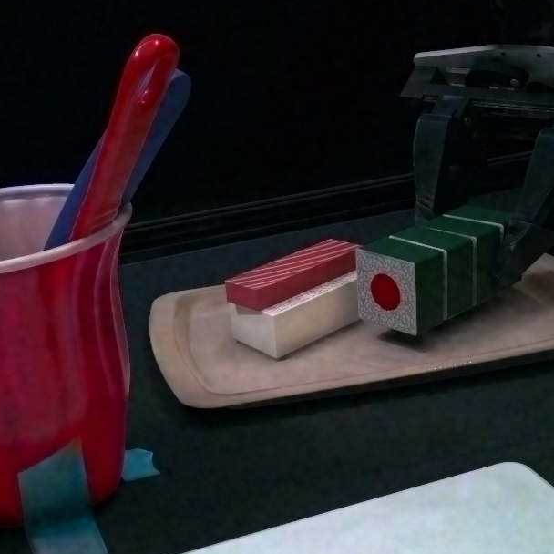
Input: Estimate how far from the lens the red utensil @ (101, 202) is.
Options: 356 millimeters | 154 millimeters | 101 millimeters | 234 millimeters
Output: 356 millimeters
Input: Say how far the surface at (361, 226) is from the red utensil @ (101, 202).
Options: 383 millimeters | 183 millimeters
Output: 383 millimeters
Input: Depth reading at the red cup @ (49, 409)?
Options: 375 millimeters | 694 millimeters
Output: 375 millimeters
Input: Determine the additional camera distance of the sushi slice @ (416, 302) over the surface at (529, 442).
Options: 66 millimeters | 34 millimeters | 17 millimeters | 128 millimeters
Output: 66 millimeters
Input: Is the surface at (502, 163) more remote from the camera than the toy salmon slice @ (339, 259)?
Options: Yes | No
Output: Yes
